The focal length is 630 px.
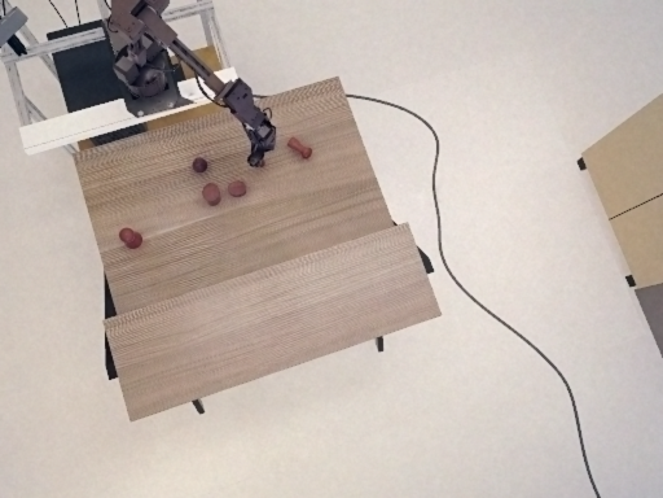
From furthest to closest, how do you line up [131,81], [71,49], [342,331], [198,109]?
[198,109]
[71,49]
[131,81]
[342,331]

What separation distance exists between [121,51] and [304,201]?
513mm

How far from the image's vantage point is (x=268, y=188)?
1.406 meters

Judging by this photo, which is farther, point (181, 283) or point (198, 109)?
point (198, 109)

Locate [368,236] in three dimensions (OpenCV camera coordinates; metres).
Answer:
(0.075, -0.025, 1.270)

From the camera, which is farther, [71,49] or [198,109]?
[198,109]

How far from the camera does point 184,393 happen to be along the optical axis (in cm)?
118.6

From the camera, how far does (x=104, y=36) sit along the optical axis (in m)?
1.474

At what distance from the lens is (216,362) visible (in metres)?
1.201

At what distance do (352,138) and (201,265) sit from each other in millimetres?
448

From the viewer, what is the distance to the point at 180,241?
136.9 cm

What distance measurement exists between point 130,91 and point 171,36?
0.377 metres

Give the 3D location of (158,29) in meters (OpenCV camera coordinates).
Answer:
(-0.298, -0.379, 1.082)

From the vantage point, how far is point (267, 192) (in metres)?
1.404

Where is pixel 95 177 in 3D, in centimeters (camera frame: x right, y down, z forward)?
(-52.1, -15.8, 138.4)

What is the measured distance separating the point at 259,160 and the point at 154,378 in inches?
18.67

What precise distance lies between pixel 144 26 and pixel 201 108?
94.7 cm

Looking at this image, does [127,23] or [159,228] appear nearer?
[127,23]

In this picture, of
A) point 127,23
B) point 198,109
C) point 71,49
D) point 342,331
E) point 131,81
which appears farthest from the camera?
point 198,109

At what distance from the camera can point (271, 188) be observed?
1.407 meters

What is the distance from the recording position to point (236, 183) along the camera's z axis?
138.6 cm

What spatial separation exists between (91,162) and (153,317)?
1.358 feet

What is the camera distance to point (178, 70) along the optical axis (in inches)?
78.27
